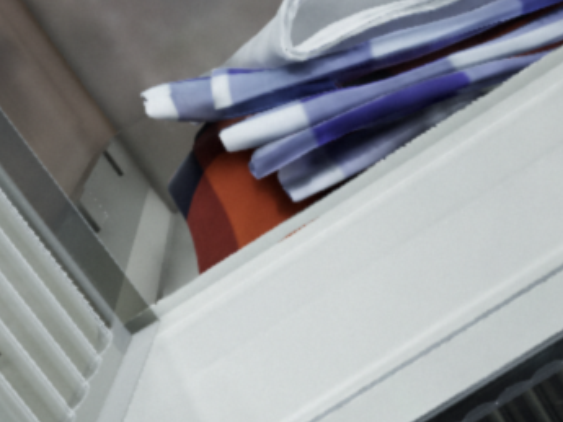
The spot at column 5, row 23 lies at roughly 45.6 cm from the camera.
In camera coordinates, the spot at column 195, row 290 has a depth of 24.4 cm.
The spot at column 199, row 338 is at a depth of 23.4 cm.
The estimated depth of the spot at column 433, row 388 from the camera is 24.4 cm.
